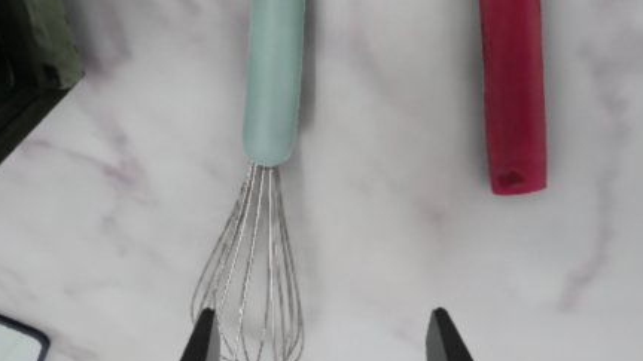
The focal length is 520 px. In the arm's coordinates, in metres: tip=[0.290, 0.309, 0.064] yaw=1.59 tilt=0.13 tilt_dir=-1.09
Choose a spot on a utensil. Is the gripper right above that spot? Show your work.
Utensil: at (518, 8)
Spot straight below the gripper: (349, 87)
Gap right in the picture ~ 0.054 m
Gap up in the picture ~ 0.040 m
Picture right, in the arm's axes = (cos(yaw), sin(yaw)) = (cos(1.59), sin(1.59)) = (-0.019, 1.000)
Picture up, in the arm's axes = (-sin(yaw), cos(yaw)) = (-1.000, -0.019)
Move = gap right * picture right + gap up * picture up = 0.054 * (-0.019, 1.000) + 0.040 * (-1.000, -0.019) = (-0.041, 0.053) m
Target = tip + move = (0.290, 0.309) + (-0.041, 0.053) = (0.249, 0.362) m
Length of the move = sqrt((-0.041)**2 + 0.053**2) = 0.067 m
Lined up (within 0.02 m)? 0.067 >= 0.02, so no
